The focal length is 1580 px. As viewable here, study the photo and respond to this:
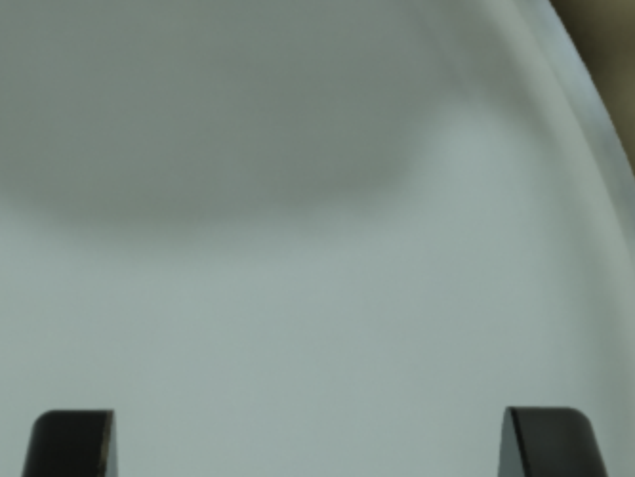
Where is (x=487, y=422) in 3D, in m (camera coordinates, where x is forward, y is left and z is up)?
(0.204, -0.022, -0.024)

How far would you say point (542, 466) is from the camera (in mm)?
122

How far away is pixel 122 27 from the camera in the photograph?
19.9 cm

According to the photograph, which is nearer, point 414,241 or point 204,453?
point 414,241

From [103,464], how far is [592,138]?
7.4 centimetres

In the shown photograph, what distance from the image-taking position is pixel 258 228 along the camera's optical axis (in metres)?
0.203

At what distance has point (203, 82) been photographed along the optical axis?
19.9 cm

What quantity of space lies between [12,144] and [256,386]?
0.151ft

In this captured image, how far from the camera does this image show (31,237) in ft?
0.702

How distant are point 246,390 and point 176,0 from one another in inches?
2.10

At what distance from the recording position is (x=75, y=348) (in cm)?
21.8

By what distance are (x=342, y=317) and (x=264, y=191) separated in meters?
0.019

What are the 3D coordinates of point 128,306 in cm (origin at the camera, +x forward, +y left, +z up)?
(21.3, 2.6, -0.9)

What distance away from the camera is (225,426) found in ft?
0.707

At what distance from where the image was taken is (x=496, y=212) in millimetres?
193

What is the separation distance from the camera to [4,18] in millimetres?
204

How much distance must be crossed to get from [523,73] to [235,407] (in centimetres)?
6.3

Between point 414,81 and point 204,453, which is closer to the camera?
point 414,81

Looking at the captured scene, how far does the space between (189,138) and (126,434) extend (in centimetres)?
4.6

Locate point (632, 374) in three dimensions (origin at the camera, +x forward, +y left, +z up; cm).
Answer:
(18.9, -3.7, -1.6)
